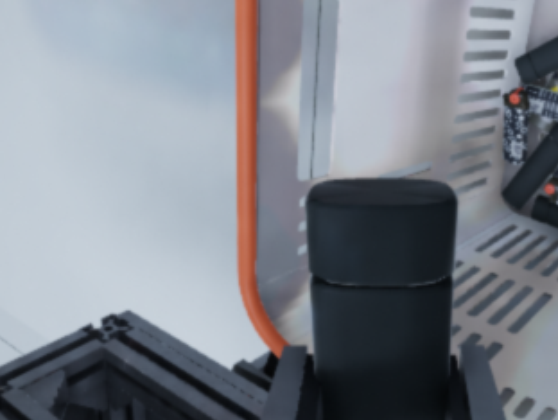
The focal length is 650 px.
1. Say the depth of the spot at (x=354, y=9).
The spot at (x=354, y=9) has a depth from the camera of 386 mm.
2. Which has more distance from the camera: the spot at (x=262, y=309) or the spot at (x=384, y=241)?
Looking at the spot at (x=384, y=241) and the spot at (x=262, y=309), the one further back is the spot at (x=262, y=309).
3. Find the distance between the spot at (x=334, y=336) and the camera.
The distance from the camera to the spot at (x=334, y=336) is 97 mm.
4. I need to know if the spot at (x=508, y=408) is closer than 160 mm to the camera.
nope
5. Out of the spot at (x=397, y=219) and the spot at (x=67, y=340), which is closer in?
In the comparison between the spot at (x=397, y=219) and the spot at (x=67, y=340), the closer to the camera is the spot at (x=397, y=219).
6. Distance between the spot at (x=354, y=9) and the spot at (x=262, y=309) please
The real-world distance between the spot at (x=354, y=9) and the spot at (x=262, y=309) is approximately 196 mm.
7. How far do you reckon the spot at (x=67, y=340) is from the spot at (x=334, y=336)?
From the spot at (x=67, y=340) to the spot at (x=334, y=336) it is 426 mm.
